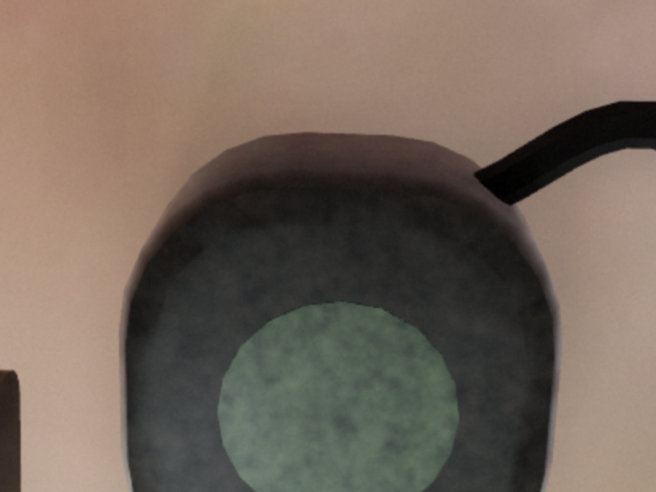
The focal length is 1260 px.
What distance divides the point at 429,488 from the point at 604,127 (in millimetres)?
50

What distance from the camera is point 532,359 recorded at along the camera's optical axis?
15.4 cm

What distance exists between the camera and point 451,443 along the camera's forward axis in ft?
0.51

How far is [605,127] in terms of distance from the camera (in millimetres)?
154

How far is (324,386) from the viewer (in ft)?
0.51

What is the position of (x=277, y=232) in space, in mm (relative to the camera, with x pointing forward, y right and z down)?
(150, -6, -2)

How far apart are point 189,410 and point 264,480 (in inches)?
0.51

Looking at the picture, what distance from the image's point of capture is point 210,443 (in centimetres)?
15.8

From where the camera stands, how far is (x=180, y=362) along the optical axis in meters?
0.15

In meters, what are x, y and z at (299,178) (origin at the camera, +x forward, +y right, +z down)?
(0.151, -0.003, -0.008)

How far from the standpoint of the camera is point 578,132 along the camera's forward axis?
155 mm

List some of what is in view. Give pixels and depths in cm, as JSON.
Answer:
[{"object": "black tape measure", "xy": [347, 319], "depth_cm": 15.2}]

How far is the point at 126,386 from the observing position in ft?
0.52
